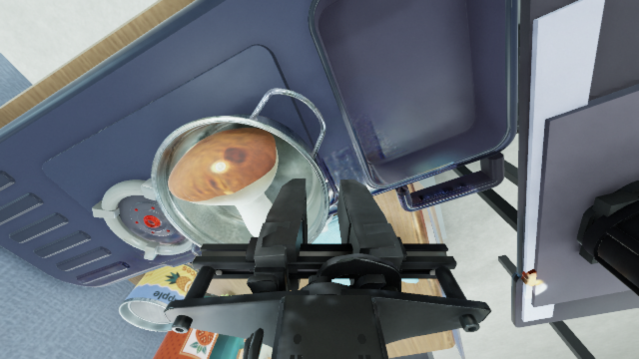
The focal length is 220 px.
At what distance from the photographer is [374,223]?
89mm

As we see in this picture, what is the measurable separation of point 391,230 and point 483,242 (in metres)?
1.446

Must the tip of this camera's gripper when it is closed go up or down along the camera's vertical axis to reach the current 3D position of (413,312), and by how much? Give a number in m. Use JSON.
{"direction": "down", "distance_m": 0.031}

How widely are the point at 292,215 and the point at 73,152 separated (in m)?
0.185

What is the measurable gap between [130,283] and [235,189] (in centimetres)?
35.0

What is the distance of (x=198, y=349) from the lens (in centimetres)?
27.6

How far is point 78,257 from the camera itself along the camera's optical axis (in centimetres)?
22.5

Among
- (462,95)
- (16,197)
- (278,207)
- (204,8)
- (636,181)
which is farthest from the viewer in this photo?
(636,181)

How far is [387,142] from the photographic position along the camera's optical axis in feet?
0.615

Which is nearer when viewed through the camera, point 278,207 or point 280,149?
point 278,207

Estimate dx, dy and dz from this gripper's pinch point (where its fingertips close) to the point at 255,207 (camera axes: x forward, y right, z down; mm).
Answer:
(9, -41, 6)

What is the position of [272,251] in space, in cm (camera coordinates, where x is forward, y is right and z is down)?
(7.8, -1.7, 2.6)

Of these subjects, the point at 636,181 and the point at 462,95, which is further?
the point at 636,181

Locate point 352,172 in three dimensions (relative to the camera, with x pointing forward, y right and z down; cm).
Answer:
(16.9, 2.5, -0.6)

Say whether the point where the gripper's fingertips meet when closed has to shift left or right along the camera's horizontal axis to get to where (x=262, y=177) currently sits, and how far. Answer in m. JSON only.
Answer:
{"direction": "left", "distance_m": 0.031}

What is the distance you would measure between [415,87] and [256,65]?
0.376 ft

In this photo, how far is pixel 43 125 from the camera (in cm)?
15.5

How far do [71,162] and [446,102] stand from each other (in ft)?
0.942

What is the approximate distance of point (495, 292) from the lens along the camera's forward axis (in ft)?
4.680

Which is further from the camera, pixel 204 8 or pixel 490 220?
pixel 490 220

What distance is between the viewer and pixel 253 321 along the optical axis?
7.4 centimetres

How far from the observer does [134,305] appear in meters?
0.262

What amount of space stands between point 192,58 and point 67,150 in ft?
0.402

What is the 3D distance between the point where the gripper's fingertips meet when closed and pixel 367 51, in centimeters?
11.0

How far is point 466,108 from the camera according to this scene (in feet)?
0.564

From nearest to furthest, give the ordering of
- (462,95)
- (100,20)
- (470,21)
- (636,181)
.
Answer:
1. (470,21)
2. (462,95)
3. (636,181)
4. (100,20)

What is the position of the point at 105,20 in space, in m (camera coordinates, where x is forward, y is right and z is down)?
(0.724, -0.698, -0.519)
